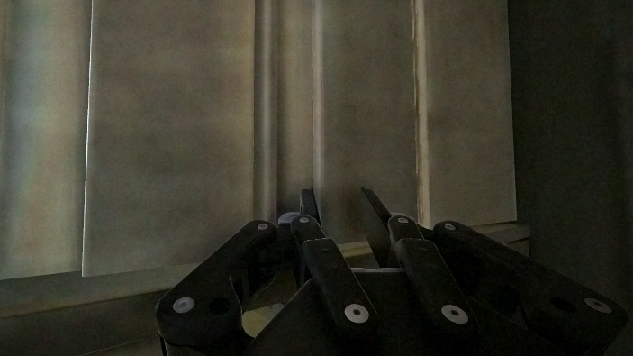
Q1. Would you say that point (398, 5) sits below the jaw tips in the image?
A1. no

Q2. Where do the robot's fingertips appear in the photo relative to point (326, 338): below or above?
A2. above

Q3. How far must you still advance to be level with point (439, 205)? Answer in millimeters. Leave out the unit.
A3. 92

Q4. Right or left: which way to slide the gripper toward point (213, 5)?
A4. left

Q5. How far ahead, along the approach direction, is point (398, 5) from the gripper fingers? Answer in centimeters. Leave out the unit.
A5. 11.2

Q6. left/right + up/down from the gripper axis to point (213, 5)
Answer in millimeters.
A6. left: 66, up: 105

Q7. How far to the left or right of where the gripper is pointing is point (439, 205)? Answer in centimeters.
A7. right: 12.2

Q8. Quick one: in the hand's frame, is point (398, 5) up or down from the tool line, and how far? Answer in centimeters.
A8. up: 12.3

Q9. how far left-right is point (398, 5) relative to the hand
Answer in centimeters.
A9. right: 6.2

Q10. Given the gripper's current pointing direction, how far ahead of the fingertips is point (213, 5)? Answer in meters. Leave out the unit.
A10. 0.012

